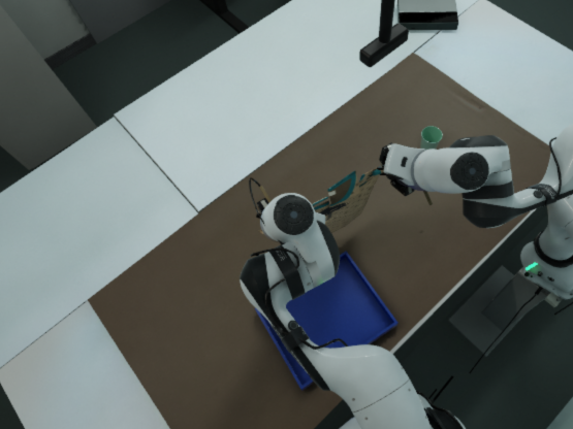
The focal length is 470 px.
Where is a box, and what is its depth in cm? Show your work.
Location: (438, 17)
Edges: (397, 13), (457, 13)
Size in the image = 457 - 397 = 60 px
Physical size: about 26.2 cm
Distance = focal length * physical size / size in the image = 470 * 26.2 / 60 = 205.2 cm
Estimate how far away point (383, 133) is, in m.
1.833
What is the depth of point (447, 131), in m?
1.819
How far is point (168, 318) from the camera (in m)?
1.537
